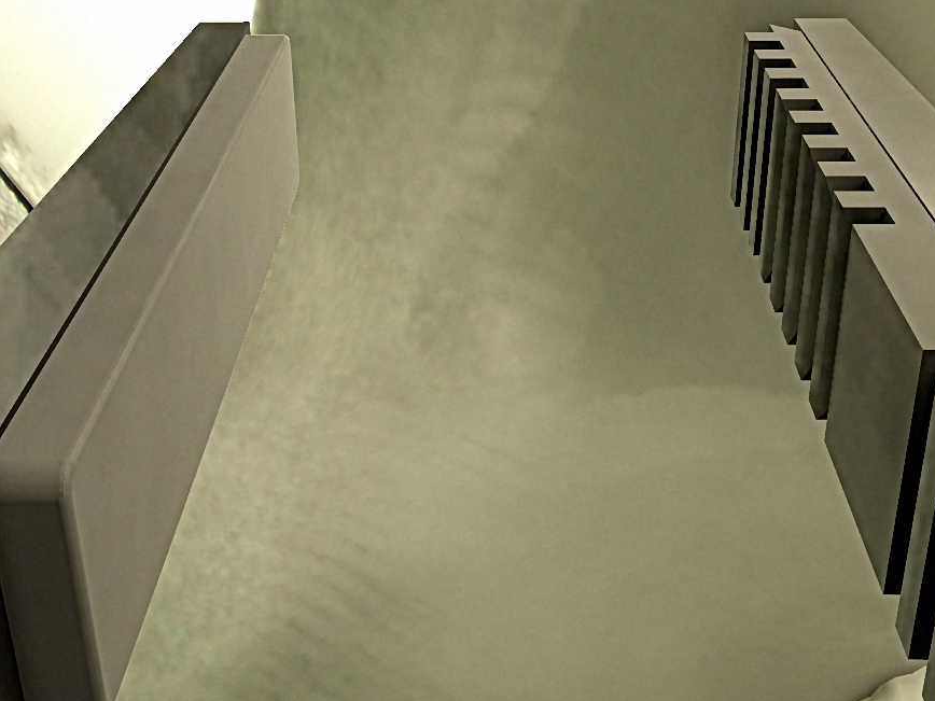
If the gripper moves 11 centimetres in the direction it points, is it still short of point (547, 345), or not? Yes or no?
No
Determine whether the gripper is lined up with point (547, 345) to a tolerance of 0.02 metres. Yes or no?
No
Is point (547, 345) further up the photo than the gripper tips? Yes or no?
No
